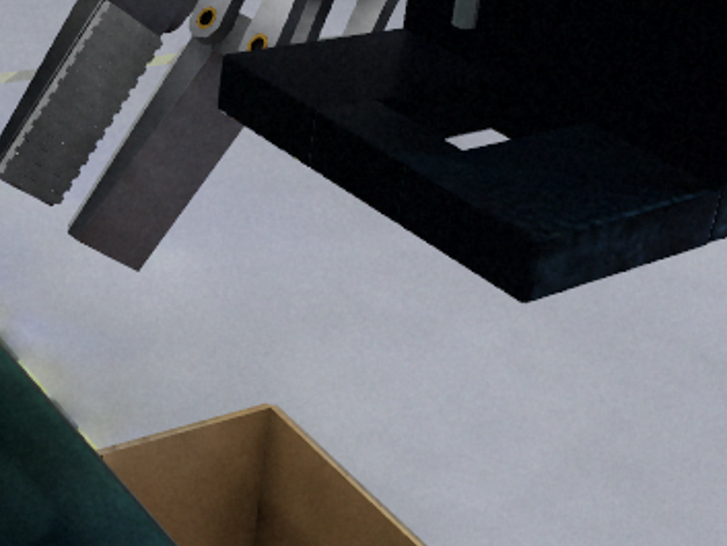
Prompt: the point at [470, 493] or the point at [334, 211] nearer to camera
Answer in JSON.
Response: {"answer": "point at [470, 493]"}

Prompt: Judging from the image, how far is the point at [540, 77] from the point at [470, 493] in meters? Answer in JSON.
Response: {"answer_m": 1.53}

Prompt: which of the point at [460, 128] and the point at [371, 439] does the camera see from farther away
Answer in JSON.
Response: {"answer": "point at [371, 439]"}

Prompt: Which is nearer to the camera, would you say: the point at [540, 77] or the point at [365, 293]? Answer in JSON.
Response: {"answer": "point at [540, 77]"}

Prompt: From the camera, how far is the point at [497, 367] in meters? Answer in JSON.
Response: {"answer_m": 1.95}

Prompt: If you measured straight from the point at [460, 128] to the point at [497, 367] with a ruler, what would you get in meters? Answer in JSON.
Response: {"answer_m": 1.76}

